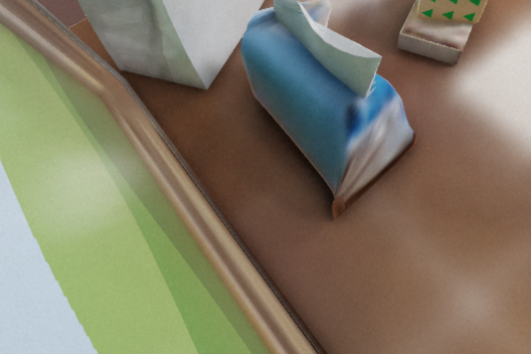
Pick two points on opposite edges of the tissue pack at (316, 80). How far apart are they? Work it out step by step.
Actual size ≈ 16.1 cm
Edges: (270, 8), (380, 179)
Size in the image = √((380 - 270)² + (179 - 8)²) = 203 px
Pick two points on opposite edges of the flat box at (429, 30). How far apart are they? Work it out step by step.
Actual size ≈ 6.0 cm
Edges: (406, 20), (463, 47)
Size in the image = √((463 - 406)² + (47 - 20)²) = 63 px
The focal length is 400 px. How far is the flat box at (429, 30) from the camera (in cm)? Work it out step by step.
Depth = focal length · actual size / size in the image = 400 · 6.0 / 63 = 38.1 cm
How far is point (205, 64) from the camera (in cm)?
37.9
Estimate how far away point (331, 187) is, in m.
0.312
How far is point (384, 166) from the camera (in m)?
0.323
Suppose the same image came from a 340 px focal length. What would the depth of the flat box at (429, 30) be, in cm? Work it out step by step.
Depth = focal length · actual size / size in the image = 340 · 6.0 / 63 = 32.4 cm
